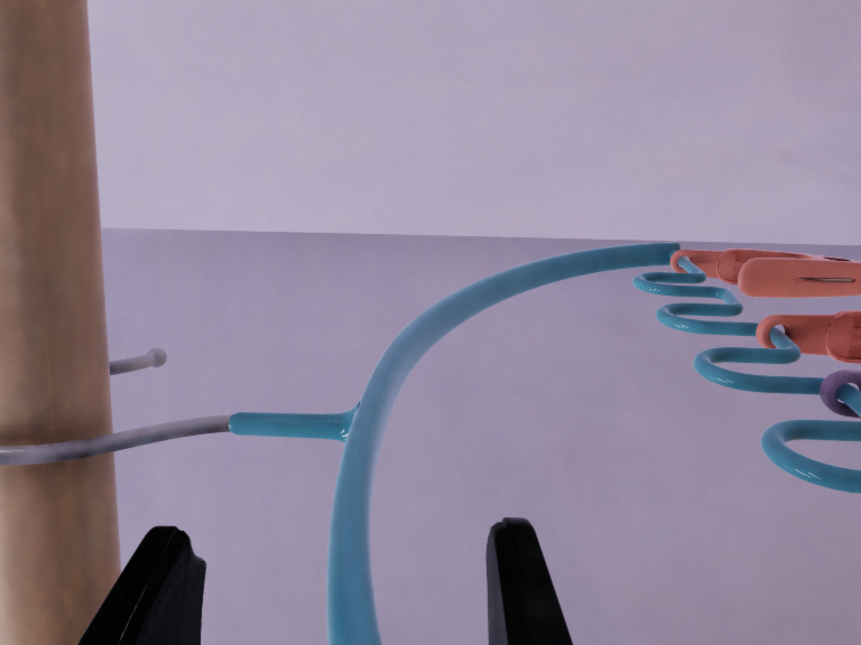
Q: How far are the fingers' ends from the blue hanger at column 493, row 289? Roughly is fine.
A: 15 cm
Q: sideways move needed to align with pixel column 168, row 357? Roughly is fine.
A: 17 cm left
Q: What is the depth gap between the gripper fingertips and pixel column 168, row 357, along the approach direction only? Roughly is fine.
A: 33 cm
